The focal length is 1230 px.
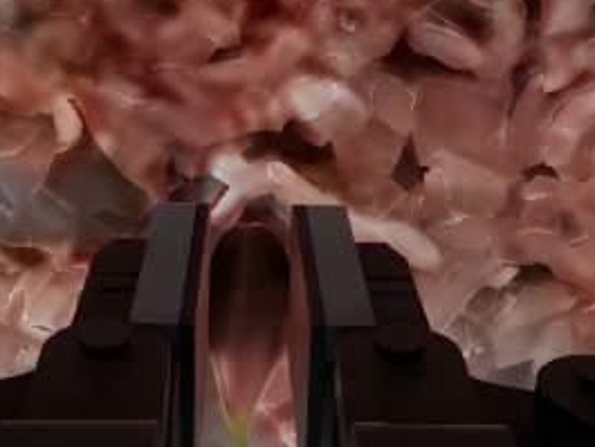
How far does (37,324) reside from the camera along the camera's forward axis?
25.0cm

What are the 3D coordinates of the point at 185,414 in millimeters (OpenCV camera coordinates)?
(-12, 20, 127)

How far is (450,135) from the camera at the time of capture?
22.3 cm

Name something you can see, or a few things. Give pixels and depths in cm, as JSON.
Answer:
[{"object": "reddish garlic clove", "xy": [263, 270], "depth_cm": 15.5}]

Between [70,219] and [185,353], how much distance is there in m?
0.120

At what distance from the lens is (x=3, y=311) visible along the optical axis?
247 mm

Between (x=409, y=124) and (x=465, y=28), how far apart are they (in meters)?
0.020

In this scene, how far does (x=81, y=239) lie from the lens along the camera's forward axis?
243mm

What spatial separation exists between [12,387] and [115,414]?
0.018 metres

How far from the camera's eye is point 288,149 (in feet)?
0.761

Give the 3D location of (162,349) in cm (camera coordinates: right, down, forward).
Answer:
(-1.3, 1.2, 11.6)

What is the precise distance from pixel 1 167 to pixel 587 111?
0.110 metres

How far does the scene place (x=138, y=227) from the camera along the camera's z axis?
239 millimetres

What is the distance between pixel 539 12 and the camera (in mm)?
219

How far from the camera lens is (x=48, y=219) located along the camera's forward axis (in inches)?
9.43
